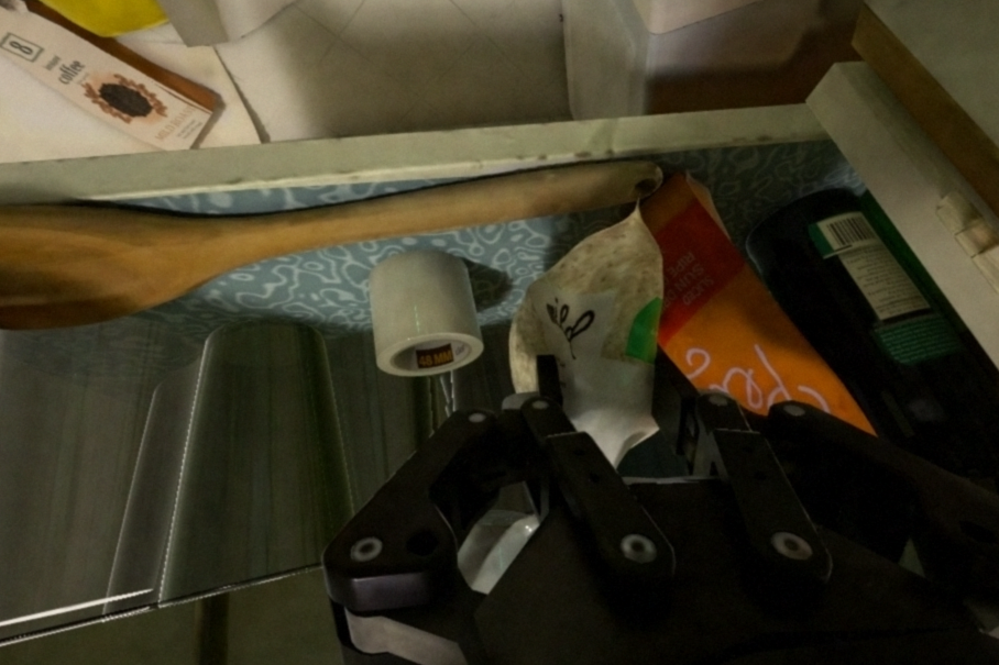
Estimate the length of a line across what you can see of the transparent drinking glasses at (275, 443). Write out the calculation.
True size ≈ 13.4 cm
Opposite edges: (251, 584), (297, 321)
Size in pixels = sqrt((297 - 251)^2 + (584 - 321)^2) = 267 px
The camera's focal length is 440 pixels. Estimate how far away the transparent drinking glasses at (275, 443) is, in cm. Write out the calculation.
Depth = focal length * true size / size in pixels = 440 * 13.4 / 267 = 22.1 cm
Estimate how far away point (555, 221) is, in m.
0.233
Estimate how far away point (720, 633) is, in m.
0.065
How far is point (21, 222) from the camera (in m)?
0.148
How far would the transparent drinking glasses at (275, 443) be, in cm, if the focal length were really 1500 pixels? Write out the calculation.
Depth = focal length * true size / size in pixels = 1500 * 13.4 / 267 = 75.3 cm
